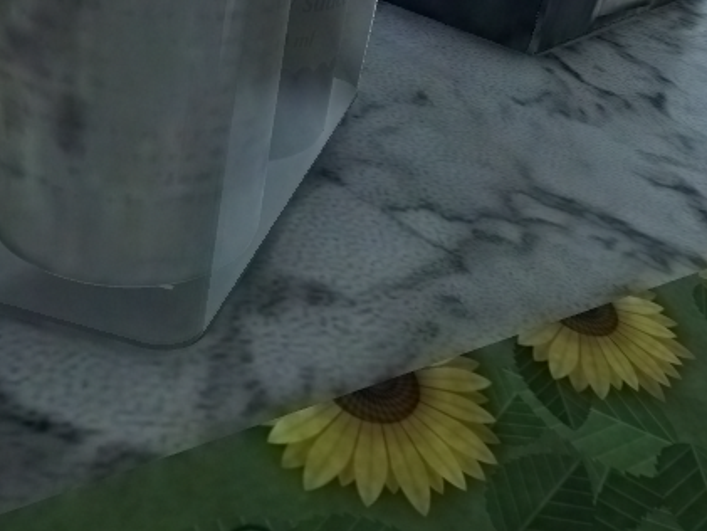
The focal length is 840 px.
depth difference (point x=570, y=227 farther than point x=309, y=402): 7 cm.
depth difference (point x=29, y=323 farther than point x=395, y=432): 4 cm.
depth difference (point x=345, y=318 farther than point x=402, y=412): 5 cm.
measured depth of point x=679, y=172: 25 cm.
